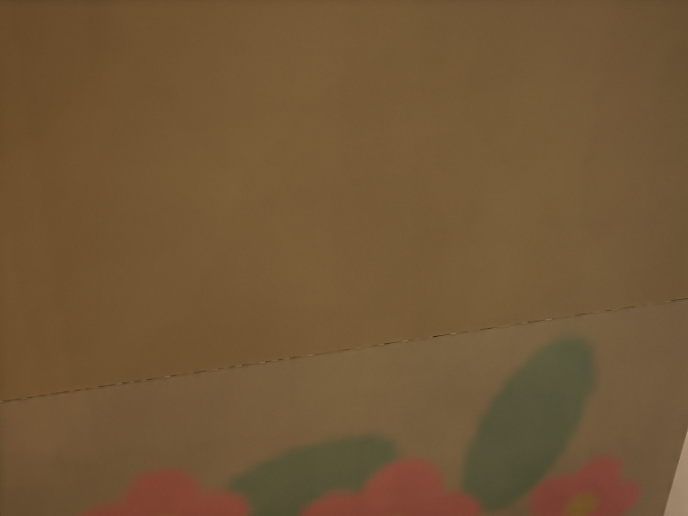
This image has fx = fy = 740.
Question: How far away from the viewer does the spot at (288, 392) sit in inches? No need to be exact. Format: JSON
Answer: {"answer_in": 3}

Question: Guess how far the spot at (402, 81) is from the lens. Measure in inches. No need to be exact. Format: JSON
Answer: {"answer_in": 3}

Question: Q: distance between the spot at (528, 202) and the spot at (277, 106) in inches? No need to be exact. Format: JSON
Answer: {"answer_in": 1}

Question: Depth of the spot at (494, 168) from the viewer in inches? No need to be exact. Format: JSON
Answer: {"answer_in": 3}

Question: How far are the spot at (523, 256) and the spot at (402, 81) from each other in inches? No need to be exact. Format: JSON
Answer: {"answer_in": 1}

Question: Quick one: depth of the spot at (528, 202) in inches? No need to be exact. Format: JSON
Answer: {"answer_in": 3}

